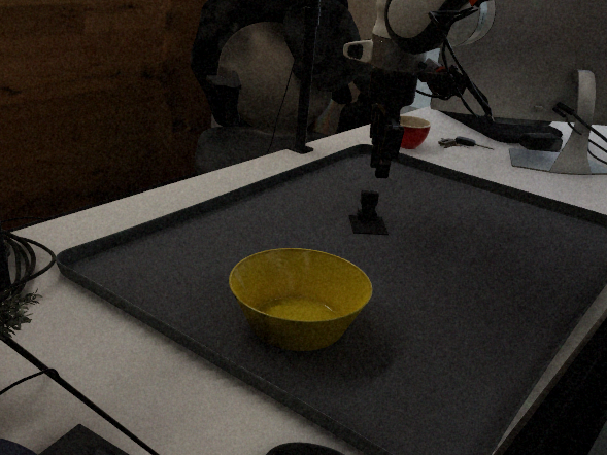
distance camera to the coiled black cable at <28, 275> (m) ... 0.86
the yellow bowl at <325, 306>/the power brick at <542, 140> closer to camera ... yellow bowl
the dark square plate at <366, 218> distance from viewpoint (m) ... 1.13
